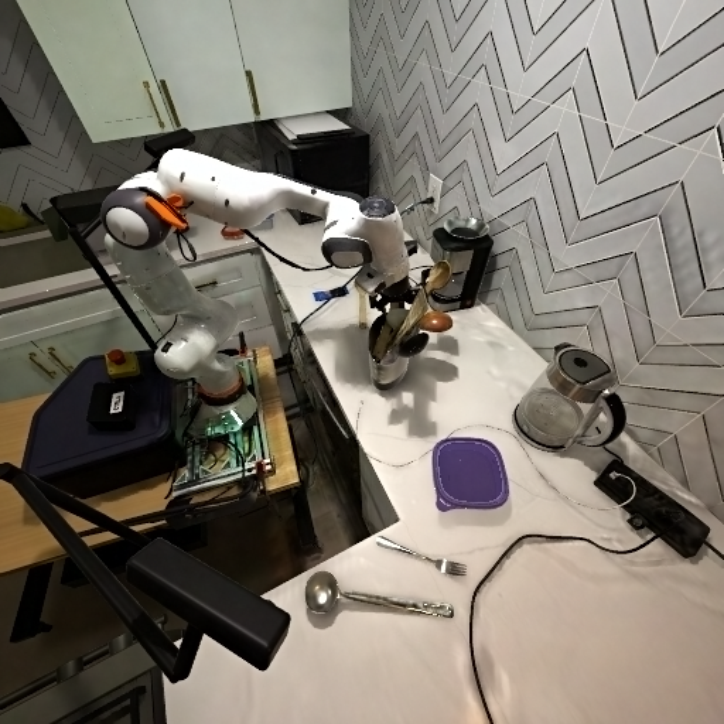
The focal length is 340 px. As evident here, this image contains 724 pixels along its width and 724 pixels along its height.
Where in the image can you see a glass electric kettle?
(556, 419)

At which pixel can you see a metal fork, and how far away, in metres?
[383, 540], 0.743 metres

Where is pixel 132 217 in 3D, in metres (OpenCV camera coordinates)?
(-0.399, -0.252, 0.599)

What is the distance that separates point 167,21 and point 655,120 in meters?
1.557

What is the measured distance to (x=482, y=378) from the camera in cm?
103.0

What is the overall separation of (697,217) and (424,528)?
2.611 ft

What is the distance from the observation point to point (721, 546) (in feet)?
2.388

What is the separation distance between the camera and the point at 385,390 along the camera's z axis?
1006mm

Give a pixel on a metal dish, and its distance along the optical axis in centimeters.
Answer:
(454, 224), 110.4 centimeters

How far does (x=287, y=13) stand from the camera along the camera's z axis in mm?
1335

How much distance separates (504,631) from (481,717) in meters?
0.131

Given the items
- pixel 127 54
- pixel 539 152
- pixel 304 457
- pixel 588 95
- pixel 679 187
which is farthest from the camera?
pixel 304 457

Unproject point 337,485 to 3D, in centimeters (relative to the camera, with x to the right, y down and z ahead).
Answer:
(-12.6, 62.8, 174.9)

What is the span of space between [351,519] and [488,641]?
3.522ft

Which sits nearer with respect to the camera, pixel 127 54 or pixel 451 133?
pixel 451 133

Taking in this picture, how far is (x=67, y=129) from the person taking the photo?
1521 millimetres

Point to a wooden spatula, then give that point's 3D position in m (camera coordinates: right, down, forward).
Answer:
[410, 320], at (0.118, -0.101, 0.837)

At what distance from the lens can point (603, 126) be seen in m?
0.712

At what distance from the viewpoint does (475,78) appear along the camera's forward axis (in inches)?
37.69

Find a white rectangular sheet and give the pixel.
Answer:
[323,123]

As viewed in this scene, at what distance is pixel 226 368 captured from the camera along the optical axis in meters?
0.965

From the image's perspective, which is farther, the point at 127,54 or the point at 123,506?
the point at 127,54
